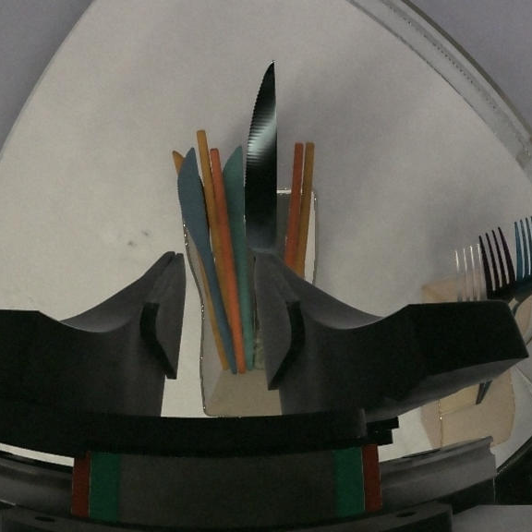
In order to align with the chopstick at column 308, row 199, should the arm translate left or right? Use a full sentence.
To center on the chopstick at column 308, row 199, the arm must translate right.
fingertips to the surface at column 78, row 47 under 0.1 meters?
no
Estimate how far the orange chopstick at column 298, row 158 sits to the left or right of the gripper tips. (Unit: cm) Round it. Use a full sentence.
The left/right gap between the gripper fingers and the orange chopstick at column 298, row 158 measures 4 centimeters to the right.
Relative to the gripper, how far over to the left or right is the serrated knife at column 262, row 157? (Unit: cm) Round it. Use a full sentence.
Relative to the jaws, the side-to-side position of the serrated knife at column 262, row 157 is 2 centimeters to the right.
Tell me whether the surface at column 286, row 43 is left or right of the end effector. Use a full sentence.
The surface at column 286, row 43 lies to the gripper's right.
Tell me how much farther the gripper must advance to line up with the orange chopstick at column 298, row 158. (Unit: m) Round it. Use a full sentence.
The orange chopstick at column 298, row 158 lies ahead of the gripper tips, along the gripper axis, by 0.05 meters.
